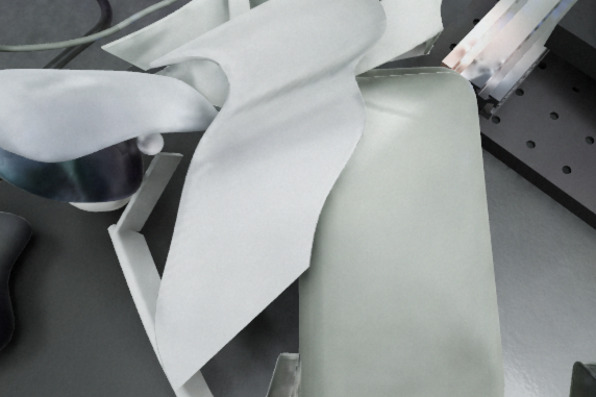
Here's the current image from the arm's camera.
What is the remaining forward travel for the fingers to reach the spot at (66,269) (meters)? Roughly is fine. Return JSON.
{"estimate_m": 0.11}
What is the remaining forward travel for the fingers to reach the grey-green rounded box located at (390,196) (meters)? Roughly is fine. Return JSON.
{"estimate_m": 0.05}
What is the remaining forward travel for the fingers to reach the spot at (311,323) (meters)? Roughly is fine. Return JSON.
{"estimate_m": 0.03}
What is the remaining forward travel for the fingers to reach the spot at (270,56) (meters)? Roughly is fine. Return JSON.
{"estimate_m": 0.03}
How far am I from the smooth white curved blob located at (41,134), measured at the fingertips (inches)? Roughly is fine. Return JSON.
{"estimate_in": 6}
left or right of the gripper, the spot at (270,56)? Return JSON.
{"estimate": "left"}
